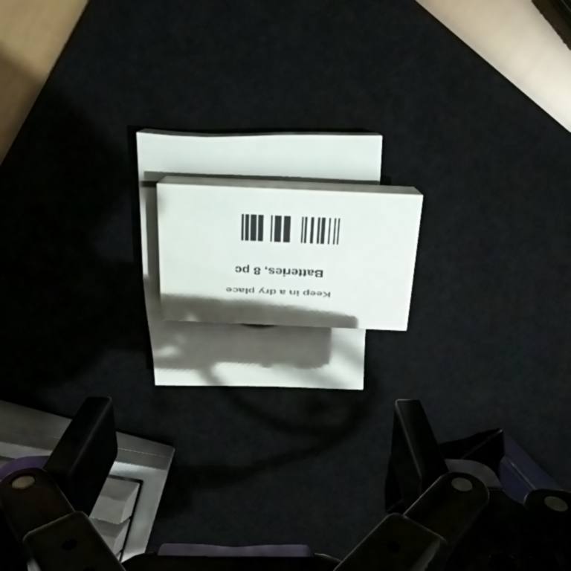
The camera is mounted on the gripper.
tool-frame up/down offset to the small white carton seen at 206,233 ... 5.2 cm up
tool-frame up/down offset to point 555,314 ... 1.2 cm up
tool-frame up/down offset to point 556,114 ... 8.8 cm up
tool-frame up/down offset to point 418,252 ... 3.7 cm up
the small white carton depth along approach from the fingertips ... 2.2 cm
